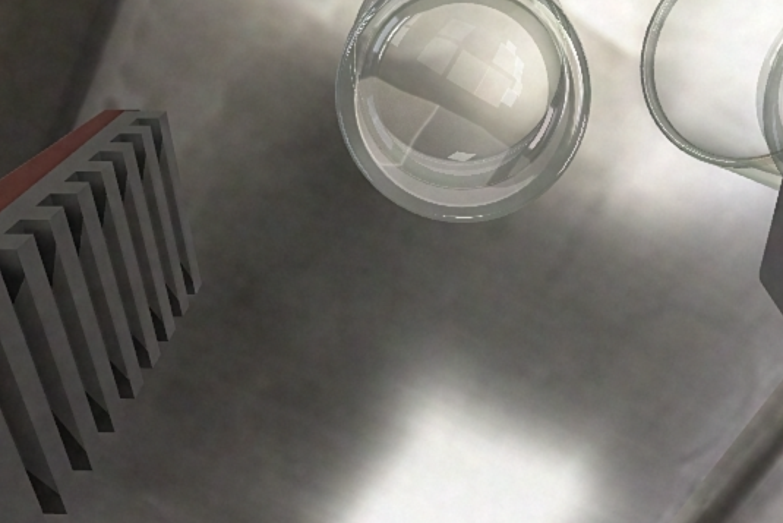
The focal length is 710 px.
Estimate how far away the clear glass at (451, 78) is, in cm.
10.9
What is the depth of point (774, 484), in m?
0.196
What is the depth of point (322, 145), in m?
0.174
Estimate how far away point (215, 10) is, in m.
0.164
